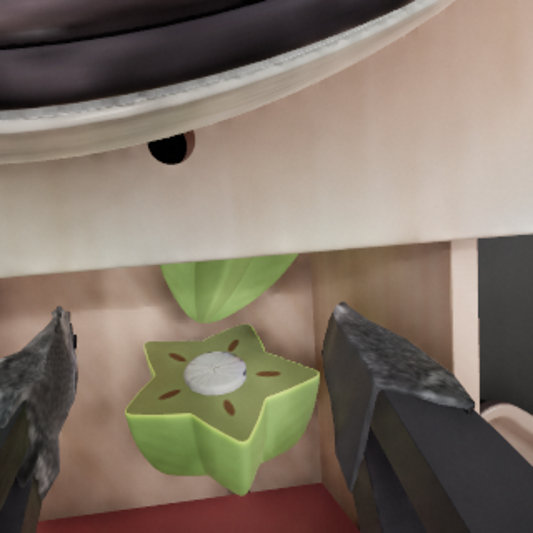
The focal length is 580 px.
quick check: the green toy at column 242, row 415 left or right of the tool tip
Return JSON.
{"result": "right"}

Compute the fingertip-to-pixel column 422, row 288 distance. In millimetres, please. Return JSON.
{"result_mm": 49}

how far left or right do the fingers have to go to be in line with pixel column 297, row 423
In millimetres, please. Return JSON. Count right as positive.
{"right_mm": 29}

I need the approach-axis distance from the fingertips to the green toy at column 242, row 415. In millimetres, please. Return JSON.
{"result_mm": 11}

